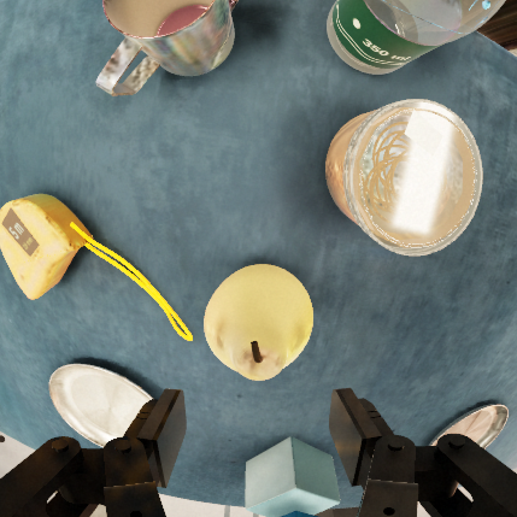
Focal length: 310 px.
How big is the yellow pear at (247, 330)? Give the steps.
Real span ≈ 6.6 cm
Opposite edges: (219, 360), (298, 280)
Apparent span = √((298 − 219)² + (360 − 280)²) = 112 px
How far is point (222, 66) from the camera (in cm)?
18.0
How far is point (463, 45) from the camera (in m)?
0.163
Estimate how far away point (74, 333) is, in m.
0.240
